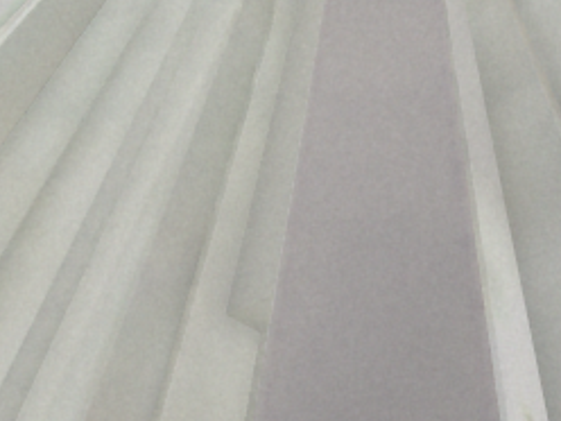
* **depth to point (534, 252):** 0.220 metres
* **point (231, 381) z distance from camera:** 0.250 metres
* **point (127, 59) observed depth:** 0.377 metres
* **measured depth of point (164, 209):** 0.264 metres
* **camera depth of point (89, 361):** 0.230 metres
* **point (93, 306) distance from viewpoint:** 0.256 metres
